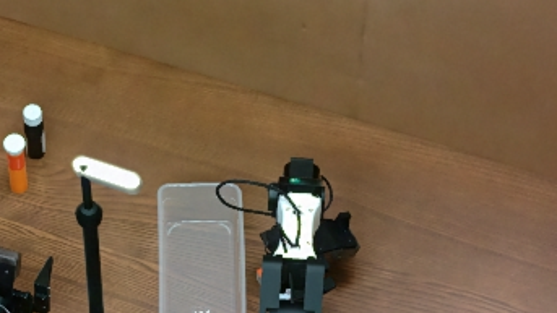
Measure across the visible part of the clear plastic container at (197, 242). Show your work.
Actual size ≈ 13.3 cm
Edges: (159, 282), (244, 282)
Apparent size = 244 − 159 = 85 px
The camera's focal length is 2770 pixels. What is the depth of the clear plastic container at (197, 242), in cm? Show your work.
Distance from the camera = focal length × actual size ÷ apparent size = 2770 × 13.3 ÷ 85 = 433.4 cm
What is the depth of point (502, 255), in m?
4.459
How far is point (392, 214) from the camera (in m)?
4.502
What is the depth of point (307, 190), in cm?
417.9
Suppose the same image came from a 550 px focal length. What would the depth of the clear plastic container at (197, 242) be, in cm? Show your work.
Distance from the camera = focal length × actual size ÷ apparent size = 550 × 13.3 ÷ 85 = 86.1 cm
